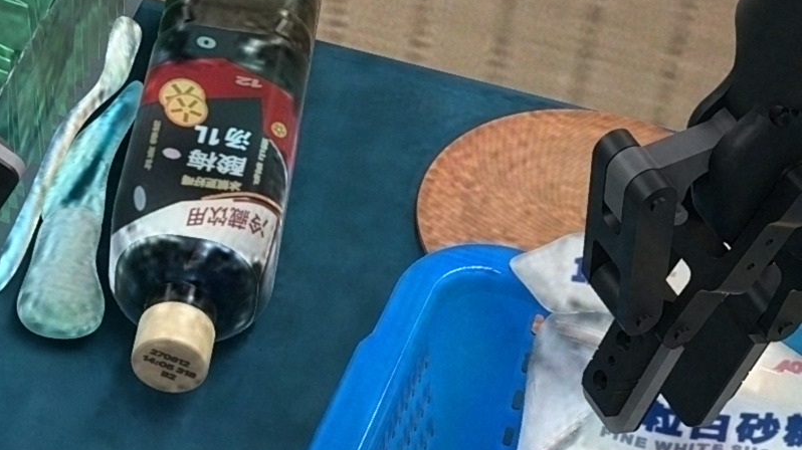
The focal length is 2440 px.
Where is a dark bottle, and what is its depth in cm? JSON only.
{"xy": [233, 100], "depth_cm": 101.1}
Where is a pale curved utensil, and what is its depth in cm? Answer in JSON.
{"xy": [126, 27], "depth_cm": 112.2}
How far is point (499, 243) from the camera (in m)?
1.06
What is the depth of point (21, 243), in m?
1.03
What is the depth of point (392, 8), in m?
1.85
